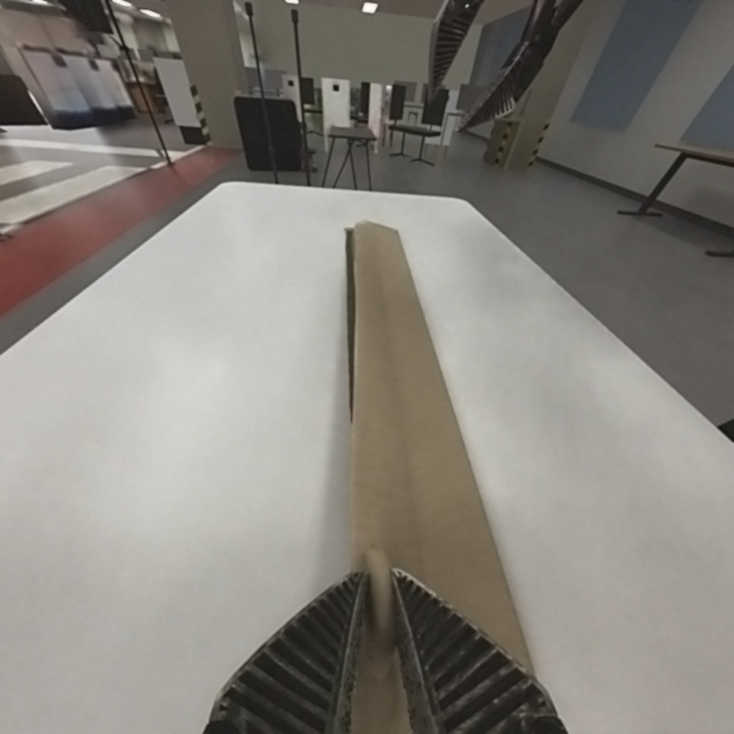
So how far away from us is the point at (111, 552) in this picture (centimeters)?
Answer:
Estimated at 13.3 cm.
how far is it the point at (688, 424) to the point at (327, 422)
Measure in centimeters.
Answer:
Best guess: 30.4 cm.
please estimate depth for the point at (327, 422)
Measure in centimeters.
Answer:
Somewhere near 19.4 cm.
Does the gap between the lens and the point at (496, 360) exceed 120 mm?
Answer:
yes
